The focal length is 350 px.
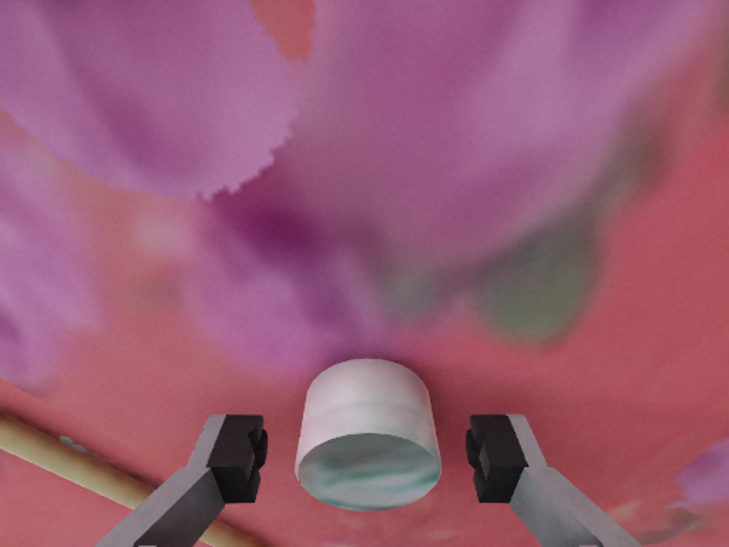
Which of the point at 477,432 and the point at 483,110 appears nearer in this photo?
the point at 483,110

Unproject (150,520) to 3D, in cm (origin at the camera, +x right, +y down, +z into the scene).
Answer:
(-4.7, 5.4, 7.7)

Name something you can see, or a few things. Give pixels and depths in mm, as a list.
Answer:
- long thin stick [16,440]: 121 mm
- short white cylinder [379,420]: 89 mm

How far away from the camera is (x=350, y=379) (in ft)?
0.332

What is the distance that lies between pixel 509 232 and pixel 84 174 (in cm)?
10.0

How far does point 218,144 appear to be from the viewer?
0.251 feet

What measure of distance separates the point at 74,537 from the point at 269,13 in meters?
0.242

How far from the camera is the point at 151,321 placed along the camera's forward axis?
10.2 cm

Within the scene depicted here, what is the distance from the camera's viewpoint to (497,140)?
76 millimetres

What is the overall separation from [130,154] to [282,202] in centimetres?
3.4

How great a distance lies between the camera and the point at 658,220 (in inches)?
3.38

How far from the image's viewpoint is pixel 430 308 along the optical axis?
10.0 cm

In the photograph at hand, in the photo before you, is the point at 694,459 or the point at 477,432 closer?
the point at 477,432

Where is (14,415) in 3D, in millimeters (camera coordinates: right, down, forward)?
(-123, 50, 124)

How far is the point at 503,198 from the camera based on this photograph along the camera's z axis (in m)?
0.083

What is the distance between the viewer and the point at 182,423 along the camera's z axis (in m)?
0.127

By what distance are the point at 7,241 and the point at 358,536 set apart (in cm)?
18.2

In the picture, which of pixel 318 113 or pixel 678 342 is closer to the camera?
pixel 318 113
